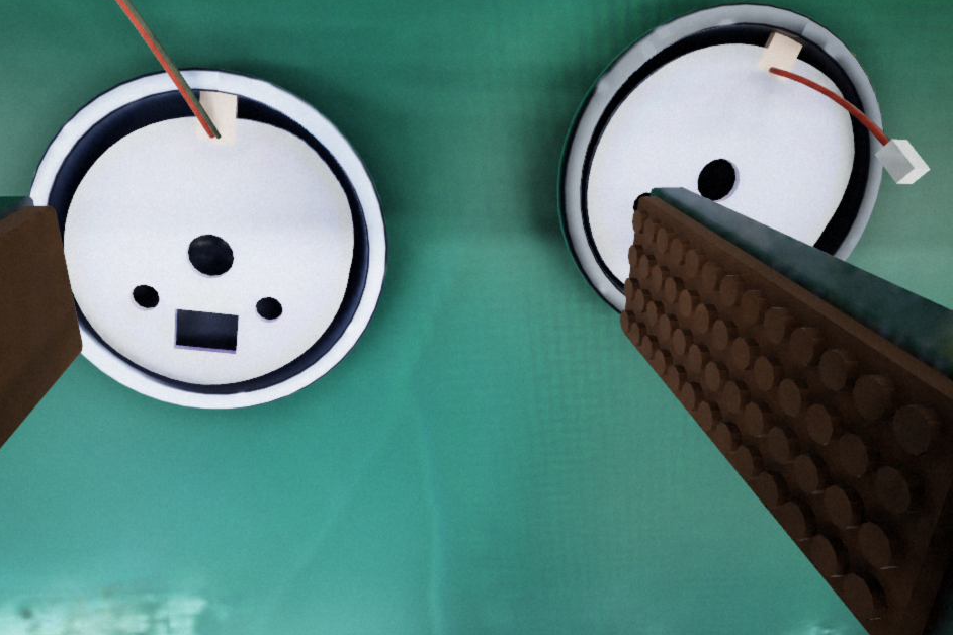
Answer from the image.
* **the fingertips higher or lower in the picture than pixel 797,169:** Lower.
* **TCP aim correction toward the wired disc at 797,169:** 8.9 cm to the right and 0.3 cm up.
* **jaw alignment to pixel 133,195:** 4.2 cm to the left and 0.1 cm up.
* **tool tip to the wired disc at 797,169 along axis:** 3.2 cm.
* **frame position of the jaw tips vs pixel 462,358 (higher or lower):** Higher.
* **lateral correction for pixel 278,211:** Left.
